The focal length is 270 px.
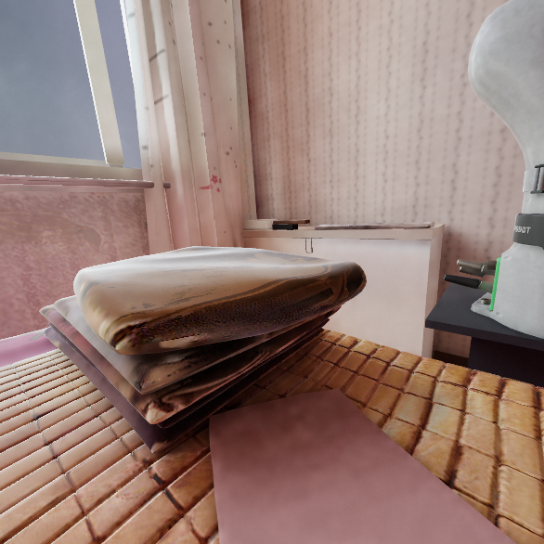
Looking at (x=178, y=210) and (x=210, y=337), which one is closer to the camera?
(x=210, y=337)

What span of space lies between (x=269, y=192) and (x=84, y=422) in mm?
1423

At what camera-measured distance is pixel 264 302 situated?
0.627ft

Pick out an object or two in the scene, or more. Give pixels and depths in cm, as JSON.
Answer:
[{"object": "folded brown garment", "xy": [157, 310], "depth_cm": 17.9}]

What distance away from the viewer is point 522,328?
0.332m

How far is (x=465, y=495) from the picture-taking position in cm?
14.9

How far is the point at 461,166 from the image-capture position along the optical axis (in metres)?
0.956

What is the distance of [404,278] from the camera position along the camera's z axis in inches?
36.73

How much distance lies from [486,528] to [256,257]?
27.9 centimetres

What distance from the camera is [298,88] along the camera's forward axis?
1286 millimetres

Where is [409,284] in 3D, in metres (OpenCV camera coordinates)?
(0.472, 0.045, 0.926)

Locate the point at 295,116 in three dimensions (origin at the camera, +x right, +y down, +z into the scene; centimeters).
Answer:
(11.3, -74.5, 132.3)

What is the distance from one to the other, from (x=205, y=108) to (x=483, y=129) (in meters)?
1.005

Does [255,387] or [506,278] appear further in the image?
[506,278]

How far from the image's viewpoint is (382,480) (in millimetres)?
154

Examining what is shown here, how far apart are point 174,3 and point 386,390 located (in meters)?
1.463

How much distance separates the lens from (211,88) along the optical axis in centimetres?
119.5
